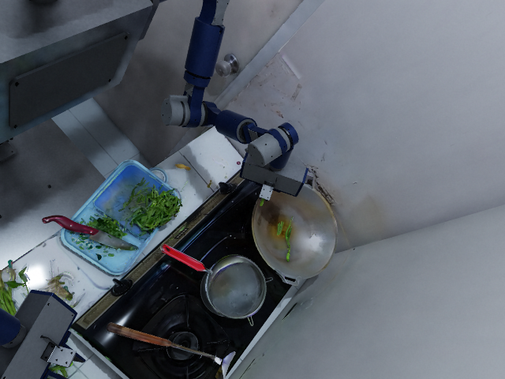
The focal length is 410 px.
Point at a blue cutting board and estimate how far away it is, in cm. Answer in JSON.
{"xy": [138, 184], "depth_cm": 119.6}
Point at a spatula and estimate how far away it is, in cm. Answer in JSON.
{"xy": [114, 330], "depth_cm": 95.3}
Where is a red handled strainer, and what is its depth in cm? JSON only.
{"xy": [237, 281], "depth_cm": 111.9}
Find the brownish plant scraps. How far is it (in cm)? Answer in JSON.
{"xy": [57, 289], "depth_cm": 102.6}
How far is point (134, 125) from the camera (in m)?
1.942
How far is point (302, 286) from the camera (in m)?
1.426
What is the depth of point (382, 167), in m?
1.119
